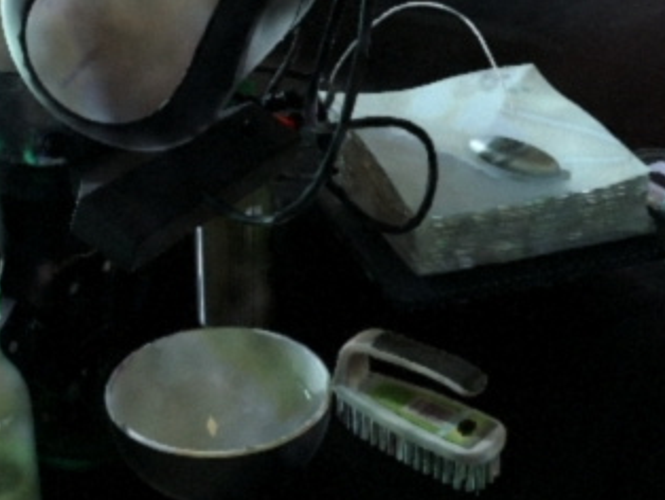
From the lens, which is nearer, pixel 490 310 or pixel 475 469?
pixel 475 469

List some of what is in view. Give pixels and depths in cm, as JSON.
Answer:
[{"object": "bowl", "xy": [257, 420], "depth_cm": 81.0}, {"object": "scrub brush", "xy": [466, 437], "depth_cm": 78.8}]

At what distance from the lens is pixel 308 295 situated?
0.965 metres

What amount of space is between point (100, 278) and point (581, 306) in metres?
0.335

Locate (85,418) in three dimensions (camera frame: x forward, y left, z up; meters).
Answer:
(0.816, 0.134, -0.092)

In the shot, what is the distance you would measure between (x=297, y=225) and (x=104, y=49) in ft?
1.623

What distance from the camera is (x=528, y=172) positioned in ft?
3.092

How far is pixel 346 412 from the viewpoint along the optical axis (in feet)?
2.751

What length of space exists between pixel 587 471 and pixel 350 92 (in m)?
0.323

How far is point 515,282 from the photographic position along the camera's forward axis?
903mm

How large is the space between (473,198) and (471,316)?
0.263 ft

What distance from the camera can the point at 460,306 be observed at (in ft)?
3.135

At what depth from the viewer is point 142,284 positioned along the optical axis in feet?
2.693

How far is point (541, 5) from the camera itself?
1.438 m

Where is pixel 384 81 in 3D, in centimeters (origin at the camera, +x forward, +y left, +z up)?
(126.9, -4.5, 14.5)

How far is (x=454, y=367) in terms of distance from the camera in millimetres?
779
